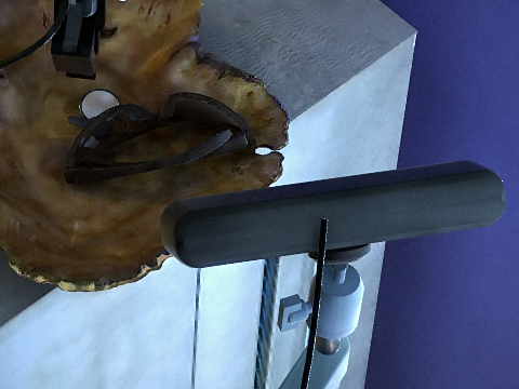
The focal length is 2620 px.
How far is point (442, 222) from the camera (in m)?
1.322
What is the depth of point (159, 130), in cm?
189.4
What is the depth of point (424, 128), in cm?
213.4
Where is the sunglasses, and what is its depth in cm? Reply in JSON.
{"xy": [191, 107], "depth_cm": 187.0}
